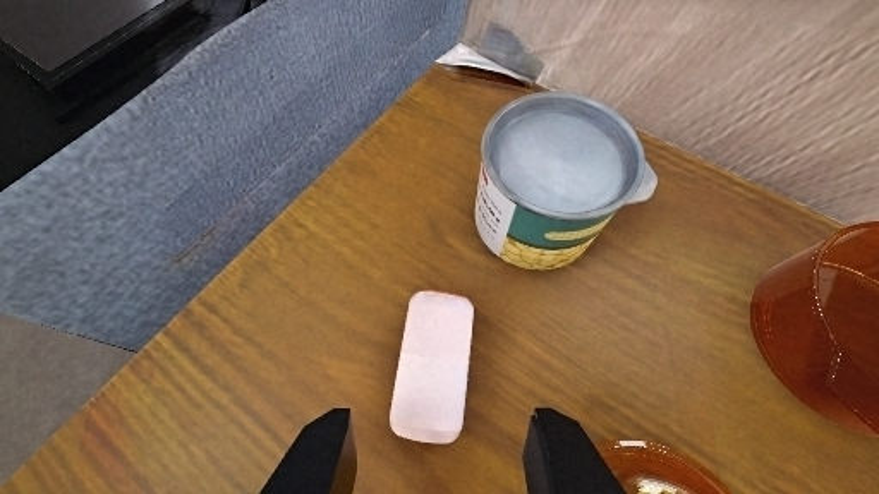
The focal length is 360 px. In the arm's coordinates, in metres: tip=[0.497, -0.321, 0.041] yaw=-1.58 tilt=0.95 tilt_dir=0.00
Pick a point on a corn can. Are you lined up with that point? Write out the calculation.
Corn can: at (533, 244)
Spot straight below the gripper: (441, 425)
Error right in the picture ≈ 0.041 m
Error up in the picture ≈ 0.072 m
Picture right, in the arm's axes = (cos(yaw), sin(yaw)) = (cos(-1.58), sin(-1.58)) = (-0.009, -1.000)
Picture up, in the arm's axes = (-sin(yaw), cos(yaw)) = (1.000, -0.009)
Move = error right * picture right + error up * picture up = 0.041 * (-0.009, -1.000) + 0.072 * (1.000, -0.009) = (0.072, -0.042) m
New position = tip + move = (0.497, -0.321) + (0.072, -0.042) = (0.569, -0.363) m
Length of the move = sqrt(0.072^2 + (-0.042)^2) = 0.083 m
Lined up (within 0.02 m)? 0.083 >= 0.02, so no
